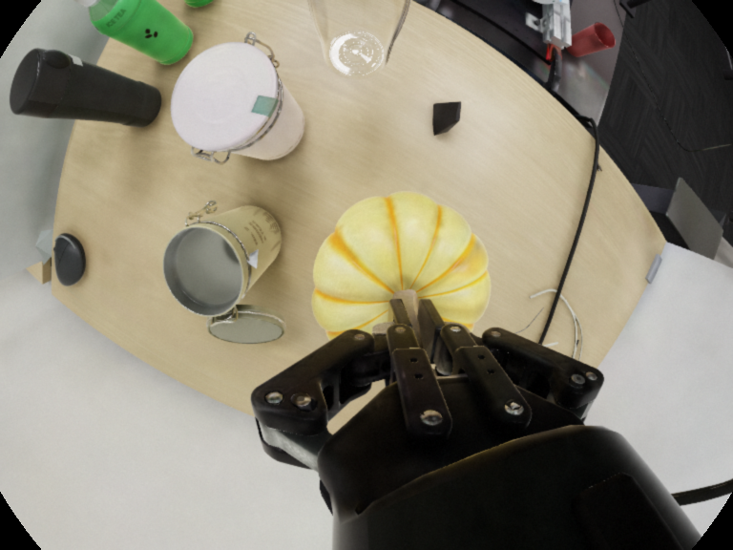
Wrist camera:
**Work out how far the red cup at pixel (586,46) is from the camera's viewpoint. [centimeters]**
32

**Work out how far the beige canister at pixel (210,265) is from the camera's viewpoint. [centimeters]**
32

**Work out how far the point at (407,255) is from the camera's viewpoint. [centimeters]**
17

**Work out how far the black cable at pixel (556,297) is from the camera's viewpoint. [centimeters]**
43

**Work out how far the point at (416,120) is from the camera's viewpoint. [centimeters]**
34

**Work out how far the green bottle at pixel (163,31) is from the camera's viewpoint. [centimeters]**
20

